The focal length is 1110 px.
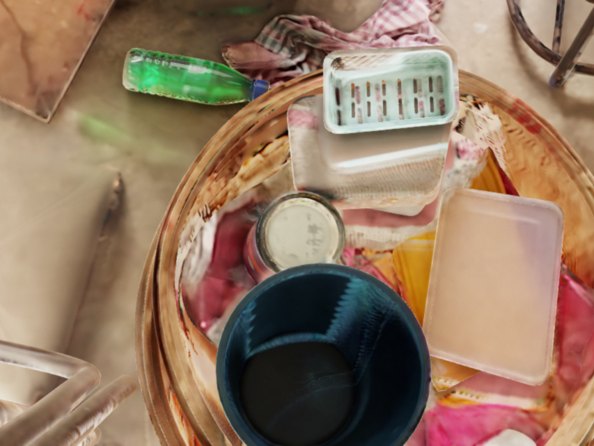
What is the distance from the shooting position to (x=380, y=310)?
3.576 feet

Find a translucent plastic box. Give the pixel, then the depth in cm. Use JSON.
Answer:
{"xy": [476, 318], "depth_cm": 114.5}

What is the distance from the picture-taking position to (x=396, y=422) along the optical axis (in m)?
1.062

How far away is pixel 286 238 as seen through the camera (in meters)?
1.116

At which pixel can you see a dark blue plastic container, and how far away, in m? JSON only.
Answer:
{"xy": [366, 380], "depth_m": 1.178}

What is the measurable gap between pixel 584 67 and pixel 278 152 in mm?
407

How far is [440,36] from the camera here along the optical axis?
4.617ft

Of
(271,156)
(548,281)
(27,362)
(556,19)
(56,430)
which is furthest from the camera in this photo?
(556,19)

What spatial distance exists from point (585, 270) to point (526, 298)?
10.1cm

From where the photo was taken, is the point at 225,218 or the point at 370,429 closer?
the point at 370,429

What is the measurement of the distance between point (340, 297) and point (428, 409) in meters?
0.185

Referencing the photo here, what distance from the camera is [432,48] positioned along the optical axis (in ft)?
3.812

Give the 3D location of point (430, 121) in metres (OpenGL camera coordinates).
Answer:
(0.136, 0.103, -1.128)

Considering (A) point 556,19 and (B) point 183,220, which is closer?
(B) point 183,220

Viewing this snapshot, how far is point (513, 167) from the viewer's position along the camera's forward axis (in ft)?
4.221

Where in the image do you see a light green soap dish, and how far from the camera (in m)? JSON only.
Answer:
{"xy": [386, 67], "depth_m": 1.185}

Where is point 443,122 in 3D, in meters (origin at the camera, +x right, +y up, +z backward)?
(0.149, 0.102, -1.128)

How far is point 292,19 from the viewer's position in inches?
55.88

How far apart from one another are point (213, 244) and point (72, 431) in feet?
1.605

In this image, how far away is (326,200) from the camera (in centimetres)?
112.7

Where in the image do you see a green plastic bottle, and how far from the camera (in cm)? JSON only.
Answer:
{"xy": [197, 81], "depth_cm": 134.3}
